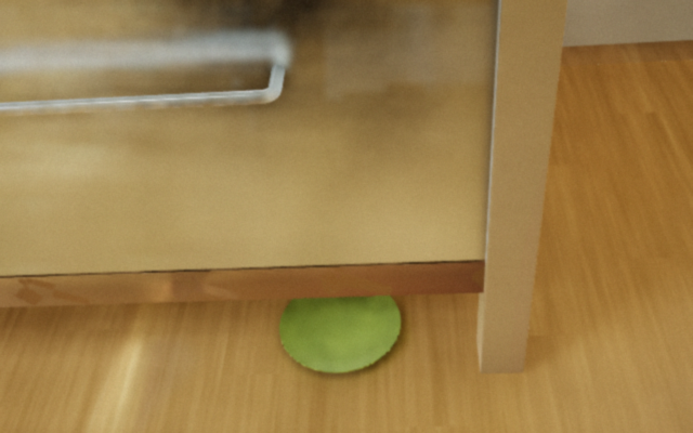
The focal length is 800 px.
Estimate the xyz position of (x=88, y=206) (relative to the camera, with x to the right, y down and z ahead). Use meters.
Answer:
(-0.225, -0.009, 0.700)

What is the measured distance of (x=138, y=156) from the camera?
66.2 centimetres

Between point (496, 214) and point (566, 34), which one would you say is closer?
point (496, 214)

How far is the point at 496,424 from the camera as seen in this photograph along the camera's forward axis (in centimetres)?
78.5

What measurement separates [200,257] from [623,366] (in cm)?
44.2

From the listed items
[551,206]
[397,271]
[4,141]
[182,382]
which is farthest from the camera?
[551,206]

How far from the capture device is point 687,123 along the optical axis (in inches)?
44.03

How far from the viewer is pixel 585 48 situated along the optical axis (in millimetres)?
1286

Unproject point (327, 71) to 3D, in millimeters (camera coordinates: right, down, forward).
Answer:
(-14, -109, 603)

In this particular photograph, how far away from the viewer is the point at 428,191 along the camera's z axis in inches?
26.68

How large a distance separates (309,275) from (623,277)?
387 millimetres

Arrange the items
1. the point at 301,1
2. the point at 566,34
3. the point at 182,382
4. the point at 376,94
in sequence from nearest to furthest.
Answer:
the point at 301,1
the point at 376,94
the point at 182,382
the point at 566,34

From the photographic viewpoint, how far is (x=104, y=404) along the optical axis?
0.84 meters

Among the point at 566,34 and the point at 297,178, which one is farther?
the point at 566,34

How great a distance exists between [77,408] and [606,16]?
954 mm

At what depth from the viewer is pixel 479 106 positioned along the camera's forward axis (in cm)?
61.9

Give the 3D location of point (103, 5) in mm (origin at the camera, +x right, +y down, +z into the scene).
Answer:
(-173, -150, 572)

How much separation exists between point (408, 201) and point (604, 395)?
11.88 inches

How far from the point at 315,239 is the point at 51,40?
0.899ft

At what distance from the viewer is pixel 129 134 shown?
647 mm

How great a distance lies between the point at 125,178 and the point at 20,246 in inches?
5.51

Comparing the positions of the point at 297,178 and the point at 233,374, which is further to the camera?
the point at 233,374

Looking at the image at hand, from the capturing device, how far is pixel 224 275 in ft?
2.47
